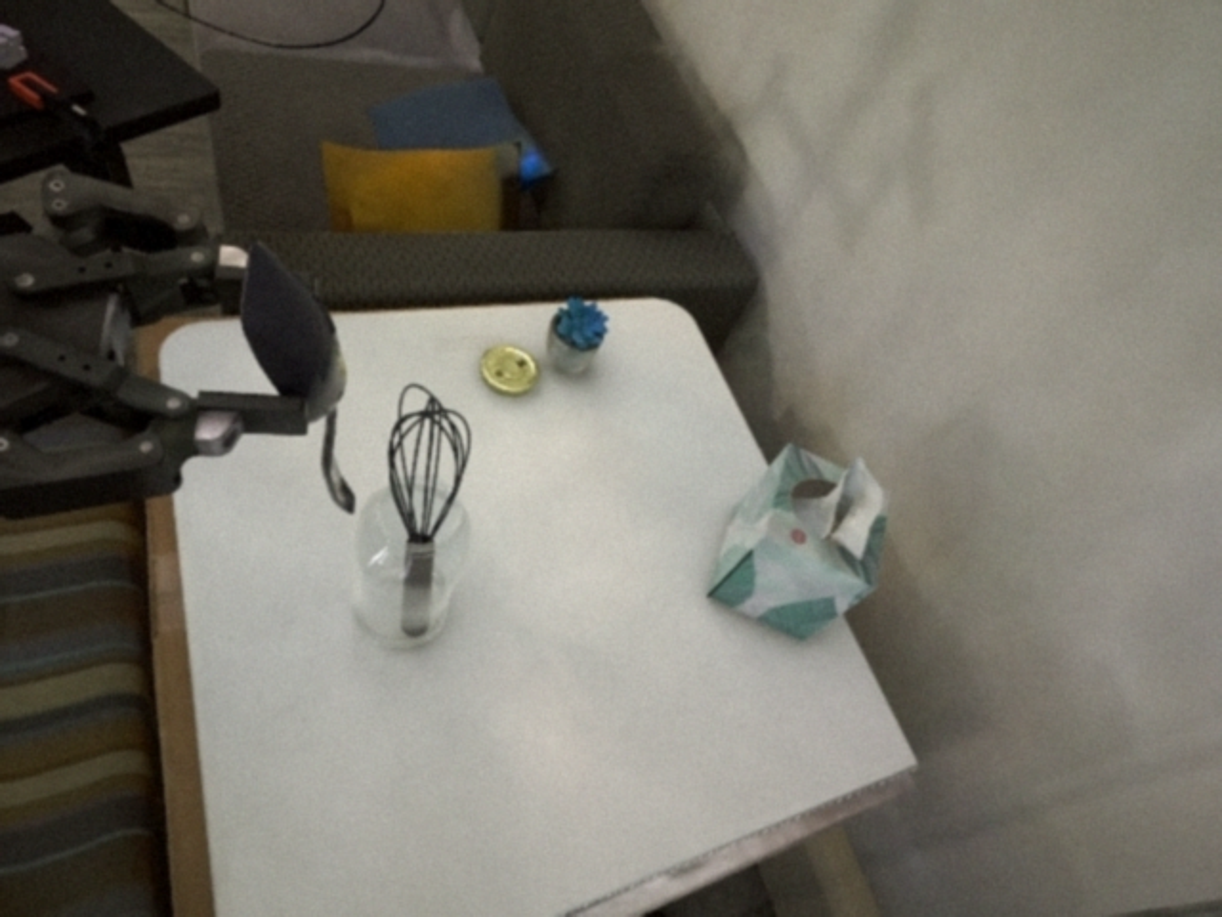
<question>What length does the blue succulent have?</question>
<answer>0.084 m</answer>
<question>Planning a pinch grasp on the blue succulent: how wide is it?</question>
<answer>0.060 m</answer>
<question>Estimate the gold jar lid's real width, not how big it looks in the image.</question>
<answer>0.064 m</answer>
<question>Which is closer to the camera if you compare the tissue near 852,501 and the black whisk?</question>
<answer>The black whisk</answer>
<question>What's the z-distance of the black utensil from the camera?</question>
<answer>0.286 m</answer>
